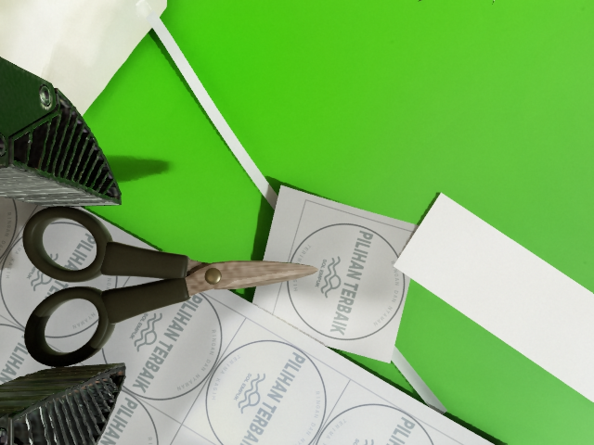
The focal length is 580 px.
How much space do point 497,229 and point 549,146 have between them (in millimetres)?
41

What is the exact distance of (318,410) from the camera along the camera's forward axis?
22.3 cm

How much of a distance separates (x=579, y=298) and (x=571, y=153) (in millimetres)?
59

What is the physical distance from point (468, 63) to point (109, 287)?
0.569ft

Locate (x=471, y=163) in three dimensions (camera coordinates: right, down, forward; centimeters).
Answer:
(7.2, -2.4, 23.8)

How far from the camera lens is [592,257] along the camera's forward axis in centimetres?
23.3

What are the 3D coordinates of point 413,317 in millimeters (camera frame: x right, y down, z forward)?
(47, 38, 232)

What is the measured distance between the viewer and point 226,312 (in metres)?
0.227

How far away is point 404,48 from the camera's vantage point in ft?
0.797

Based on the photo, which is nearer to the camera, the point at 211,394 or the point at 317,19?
the point at 211,394

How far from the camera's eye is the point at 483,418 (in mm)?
228

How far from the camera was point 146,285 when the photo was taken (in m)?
0.185

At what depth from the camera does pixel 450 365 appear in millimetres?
230

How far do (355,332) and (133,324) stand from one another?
0.088 metres

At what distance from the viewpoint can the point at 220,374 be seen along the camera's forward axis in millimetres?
225
